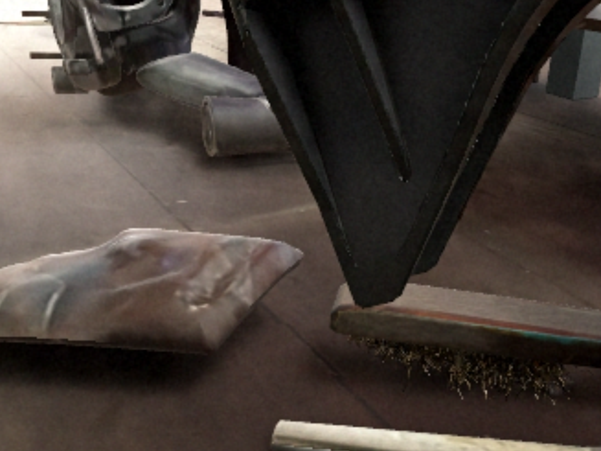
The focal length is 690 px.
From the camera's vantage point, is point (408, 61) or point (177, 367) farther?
point (177, 367)

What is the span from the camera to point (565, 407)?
347 mm

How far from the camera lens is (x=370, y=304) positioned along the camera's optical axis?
0.176m

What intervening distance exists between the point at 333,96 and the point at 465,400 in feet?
0.781

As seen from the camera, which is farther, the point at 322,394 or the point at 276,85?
the point at 322,394

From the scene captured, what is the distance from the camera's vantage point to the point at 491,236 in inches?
22.13

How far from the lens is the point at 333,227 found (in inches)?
6.84

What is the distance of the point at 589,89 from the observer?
1.072 metres

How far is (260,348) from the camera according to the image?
40.7cm

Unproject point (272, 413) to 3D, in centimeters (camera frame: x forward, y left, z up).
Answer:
(35.0, 1.4, -9.6)

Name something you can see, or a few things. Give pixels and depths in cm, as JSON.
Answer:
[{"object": "wire brush", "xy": [445, 326], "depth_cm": 35.2}, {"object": "crumpled bag", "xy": [142, 282], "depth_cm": 38.2}]

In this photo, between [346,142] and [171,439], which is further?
[171,439]

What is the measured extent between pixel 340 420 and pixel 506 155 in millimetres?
521

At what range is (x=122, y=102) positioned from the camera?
38.86 inches

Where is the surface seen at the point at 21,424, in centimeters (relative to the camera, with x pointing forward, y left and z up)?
(34.8, 13.5, -9.8)

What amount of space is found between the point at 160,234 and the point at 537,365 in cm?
23.2

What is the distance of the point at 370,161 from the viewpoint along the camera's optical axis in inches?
6.61
